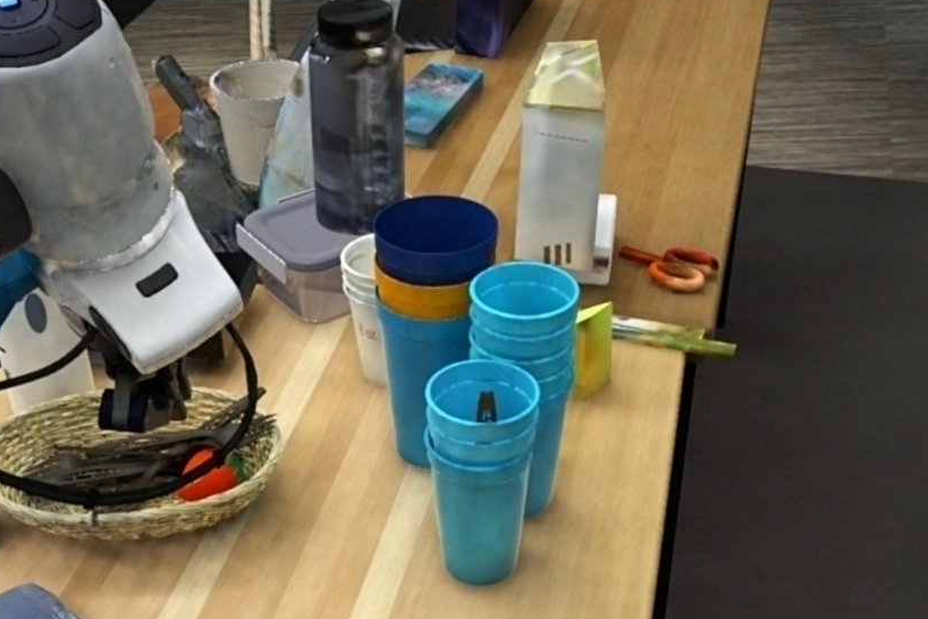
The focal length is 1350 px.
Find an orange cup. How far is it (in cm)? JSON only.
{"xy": [406, 303], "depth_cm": 98.0}
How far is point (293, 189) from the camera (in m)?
1.37
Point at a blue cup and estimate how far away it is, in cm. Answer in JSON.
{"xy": [453, 400], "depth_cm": 93.9}
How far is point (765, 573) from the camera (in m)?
2.34
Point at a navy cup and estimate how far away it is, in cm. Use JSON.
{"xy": [469, 244], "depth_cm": 103.2}
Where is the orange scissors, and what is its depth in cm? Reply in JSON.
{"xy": [630, 253], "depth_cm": 133.6}
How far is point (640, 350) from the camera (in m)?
1.21
